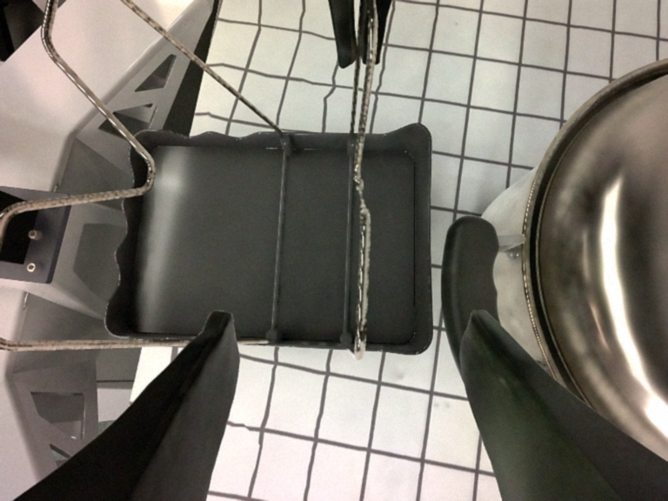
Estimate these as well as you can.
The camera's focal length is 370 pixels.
<question>Robot, is the spot at pixel (273, 206) under 30 cm from your finger tips?
A: Yes B: No</question>
<answer>A: Yes</answer>
<question>In 3D, how far are the fingertips from the silver pot located at (474, 273)?
A: 5.9 cm B: 10.4 cm</question>
<answer>A: 5.9 cm</answer>
<question>The dark grey rack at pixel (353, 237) is how far from the camera?
A: 25.5 cm B: 42.2 cm C: 15.3 cm D: 70.1 cm</question>
<answer>A: 25.5 cm</answer>
<question>How much do the fingers need to go left or right to get in line with the dark grey rack?</question>
<answer>Right 0.8 cm</answer>
<question>Tell me how much farther the gripper must advance to line up with the spot at pixel (562, 207).
A: 10.1 cm B: 15.3 cm C: 23.2 cm D: 6.7 cm</question>
<answer>D: 6.7 cm</answer>
